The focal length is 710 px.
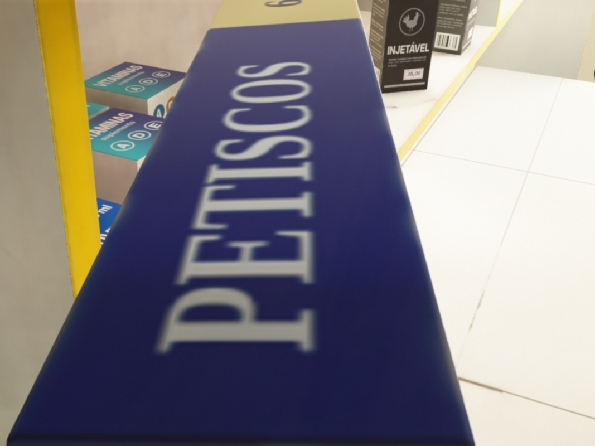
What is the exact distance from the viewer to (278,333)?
42 millimetres

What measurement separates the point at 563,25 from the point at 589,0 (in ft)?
0.263

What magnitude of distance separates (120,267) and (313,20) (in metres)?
0.066

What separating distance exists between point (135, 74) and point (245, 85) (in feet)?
1.344

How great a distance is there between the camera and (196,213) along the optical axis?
0.182 ft

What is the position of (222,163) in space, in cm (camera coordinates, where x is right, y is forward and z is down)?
(-0.7, 6.3, -0.5)

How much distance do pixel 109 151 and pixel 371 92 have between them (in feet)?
0.989

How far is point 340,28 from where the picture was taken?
0.099 meters

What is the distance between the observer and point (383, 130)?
6.8cm

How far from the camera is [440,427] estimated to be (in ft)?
0.116

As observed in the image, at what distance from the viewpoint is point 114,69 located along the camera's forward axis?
0.477 meters

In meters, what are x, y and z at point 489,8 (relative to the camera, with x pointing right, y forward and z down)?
(0.266, 0.983, -0.297)

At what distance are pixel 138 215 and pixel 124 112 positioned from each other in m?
0.366

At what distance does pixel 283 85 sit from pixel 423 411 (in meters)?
0.052

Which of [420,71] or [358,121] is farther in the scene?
[420,71]

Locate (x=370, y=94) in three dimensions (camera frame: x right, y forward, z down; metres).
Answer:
(0.008, 0.076, -0.014)

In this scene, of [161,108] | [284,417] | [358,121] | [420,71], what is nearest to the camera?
[284,417]

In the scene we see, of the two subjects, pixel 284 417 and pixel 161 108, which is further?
pixel 161 108

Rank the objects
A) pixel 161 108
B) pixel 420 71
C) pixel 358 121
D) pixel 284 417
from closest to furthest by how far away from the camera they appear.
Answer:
pixel 284 417
pixel 358 121
pixel 161 108
pixel 420 71

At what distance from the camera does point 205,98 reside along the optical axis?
78mm

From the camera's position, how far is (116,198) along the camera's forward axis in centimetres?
36.7

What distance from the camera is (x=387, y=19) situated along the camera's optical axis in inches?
27.57

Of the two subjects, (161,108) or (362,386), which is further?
(161,108)
